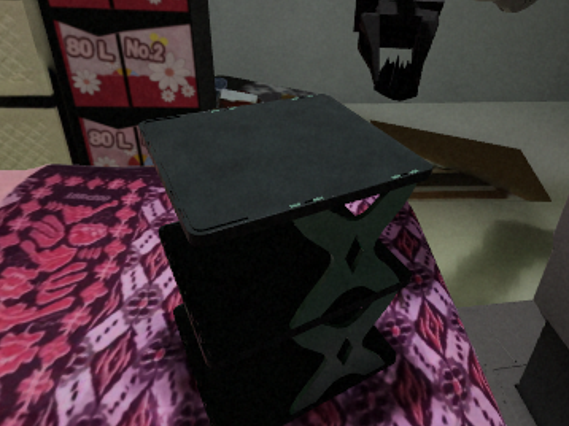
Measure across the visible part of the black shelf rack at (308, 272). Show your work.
True span ≈ 34.3 cm
Edge pixels: (276, 100), (332, 398)
Span in pixels = sqrt((332 - 276)^2 + (398 - 100)^2) = 303 px
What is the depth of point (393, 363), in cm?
52.9
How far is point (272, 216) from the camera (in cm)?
32.0
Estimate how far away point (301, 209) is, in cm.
33.2
